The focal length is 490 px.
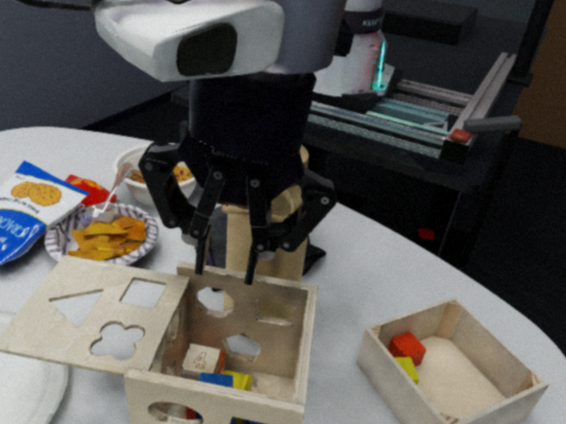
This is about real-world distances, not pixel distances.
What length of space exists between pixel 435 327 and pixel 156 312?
348mm

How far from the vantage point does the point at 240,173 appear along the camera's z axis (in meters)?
0.32

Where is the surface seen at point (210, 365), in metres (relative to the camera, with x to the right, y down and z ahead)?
(-0.066, 0.140, 0.440)

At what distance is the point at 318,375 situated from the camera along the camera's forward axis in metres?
0.55

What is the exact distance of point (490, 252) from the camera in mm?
2021

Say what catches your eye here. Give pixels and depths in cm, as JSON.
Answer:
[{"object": "wooden shape sorter", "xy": [43, 323], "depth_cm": 40.9}, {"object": "transparent utensil", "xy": [99, 210], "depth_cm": 71.0}, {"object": "wooden box", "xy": [485, 374], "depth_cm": 56.9}]

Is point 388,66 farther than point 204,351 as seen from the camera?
Yes

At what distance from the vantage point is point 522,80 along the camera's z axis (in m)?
1.12

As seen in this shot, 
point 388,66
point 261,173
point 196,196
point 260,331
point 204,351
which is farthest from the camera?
point 388,66

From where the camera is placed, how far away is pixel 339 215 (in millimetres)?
821

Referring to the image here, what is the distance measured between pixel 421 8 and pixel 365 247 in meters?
0.99

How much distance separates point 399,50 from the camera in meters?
1.29

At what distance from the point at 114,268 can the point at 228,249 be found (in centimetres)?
12.5

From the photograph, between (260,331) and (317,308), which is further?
(317,308)

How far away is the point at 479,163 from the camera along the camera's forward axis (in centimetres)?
80.6

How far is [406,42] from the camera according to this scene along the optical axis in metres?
1.36

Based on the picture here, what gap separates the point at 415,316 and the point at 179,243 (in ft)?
1.15

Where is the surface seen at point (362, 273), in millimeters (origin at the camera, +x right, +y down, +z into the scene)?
(112, 88, 705)
